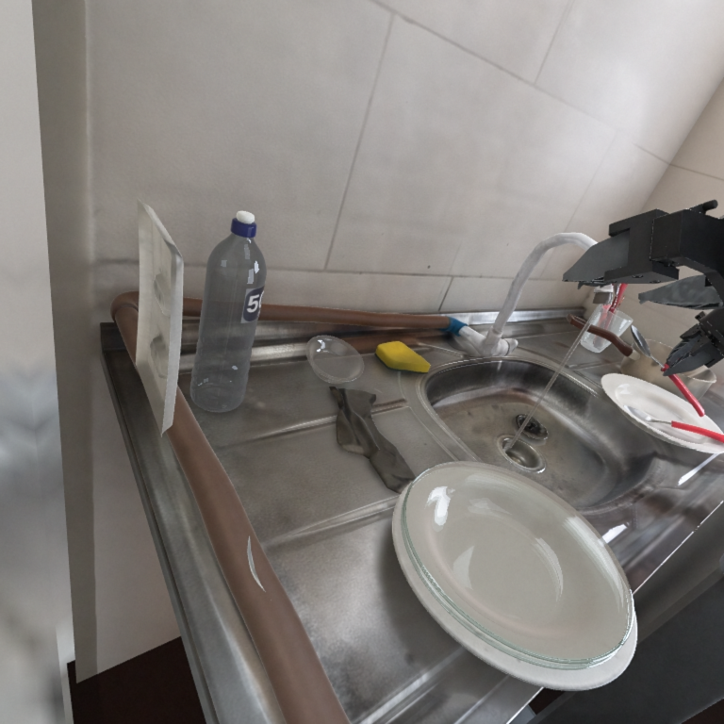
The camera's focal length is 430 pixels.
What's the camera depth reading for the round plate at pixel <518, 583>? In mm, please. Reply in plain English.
The camera is 402 mm from the round plate at pixel <518, 583>.
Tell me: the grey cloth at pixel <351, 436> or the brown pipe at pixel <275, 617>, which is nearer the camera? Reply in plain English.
Looks like the brown pipe.
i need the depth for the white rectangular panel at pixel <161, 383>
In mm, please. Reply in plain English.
The camera is 297 mm from the white rectangular panel at pixel <161, 383>.
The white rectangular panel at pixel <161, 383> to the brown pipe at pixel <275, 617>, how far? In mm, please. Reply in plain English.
Approximately 168 mm.
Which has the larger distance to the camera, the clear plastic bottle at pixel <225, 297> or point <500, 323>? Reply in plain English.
Point <500, 323>.
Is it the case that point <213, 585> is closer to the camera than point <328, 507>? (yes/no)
yes
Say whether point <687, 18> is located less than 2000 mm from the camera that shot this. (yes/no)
yes
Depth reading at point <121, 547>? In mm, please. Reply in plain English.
Point <121, 547> sits about 794 mm away.
